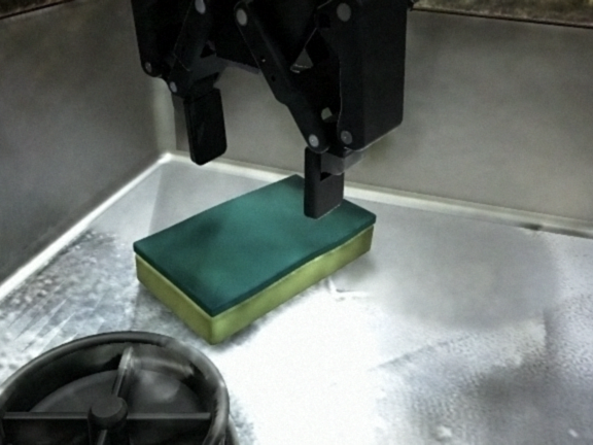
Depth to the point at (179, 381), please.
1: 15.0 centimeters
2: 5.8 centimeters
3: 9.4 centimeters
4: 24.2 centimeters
4
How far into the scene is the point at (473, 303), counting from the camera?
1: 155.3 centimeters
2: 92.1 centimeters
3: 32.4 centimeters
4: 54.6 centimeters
3
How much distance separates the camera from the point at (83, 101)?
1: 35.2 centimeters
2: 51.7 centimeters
1
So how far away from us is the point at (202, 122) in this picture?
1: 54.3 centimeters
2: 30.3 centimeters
2
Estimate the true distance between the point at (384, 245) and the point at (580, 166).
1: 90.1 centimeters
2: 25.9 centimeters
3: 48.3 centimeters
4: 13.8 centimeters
4
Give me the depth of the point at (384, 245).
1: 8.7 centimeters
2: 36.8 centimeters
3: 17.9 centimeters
2
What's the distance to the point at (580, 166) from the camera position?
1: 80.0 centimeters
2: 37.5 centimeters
2
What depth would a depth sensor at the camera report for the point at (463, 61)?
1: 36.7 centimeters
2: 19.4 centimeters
1
